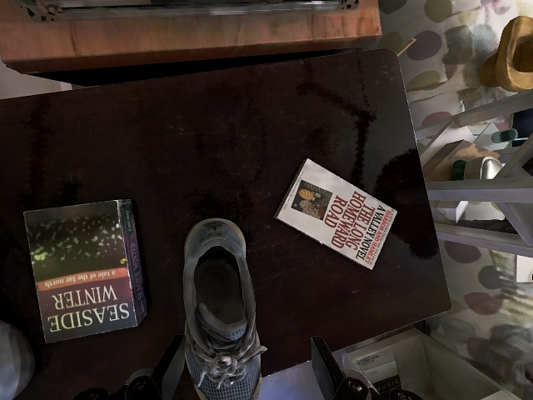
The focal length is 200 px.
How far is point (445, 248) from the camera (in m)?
0.911
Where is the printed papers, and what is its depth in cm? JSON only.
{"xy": [386, 355], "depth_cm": 108.5}
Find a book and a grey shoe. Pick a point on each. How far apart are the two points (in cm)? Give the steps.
Book: pixel (102, 277), depth ≈ 25.8 cm
Grey shoe: pixel (216, 322), depth ≈ 20.0 cm
Gap in the image plane ≈ 15.9 cm
Depth gap = 25.8 - 20.0 = 5.8 cm
Total distance = √(gap in the image plane² + depth gap²) = √(15.9² + 5.8²) = 16.9 cm
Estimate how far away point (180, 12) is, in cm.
30.9
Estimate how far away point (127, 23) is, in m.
0.306
